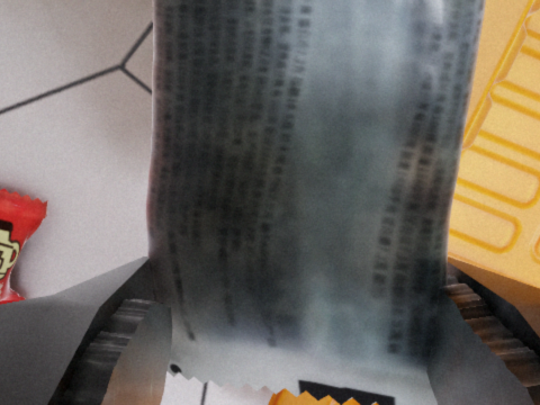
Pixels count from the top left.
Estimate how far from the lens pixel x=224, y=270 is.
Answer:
96 mm
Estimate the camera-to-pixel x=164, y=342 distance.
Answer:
96 mm
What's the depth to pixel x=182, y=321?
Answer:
106 mm
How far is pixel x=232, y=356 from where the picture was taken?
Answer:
108 mm
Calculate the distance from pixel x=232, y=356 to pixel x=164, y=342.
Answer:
15 mm
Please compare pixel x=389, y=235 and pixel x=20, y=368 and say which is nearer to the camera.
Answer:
pixel x=20, y=368
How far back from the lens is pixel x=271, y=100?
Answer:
86 mm
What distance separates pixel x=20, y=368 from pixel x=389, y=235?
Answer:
45 mm
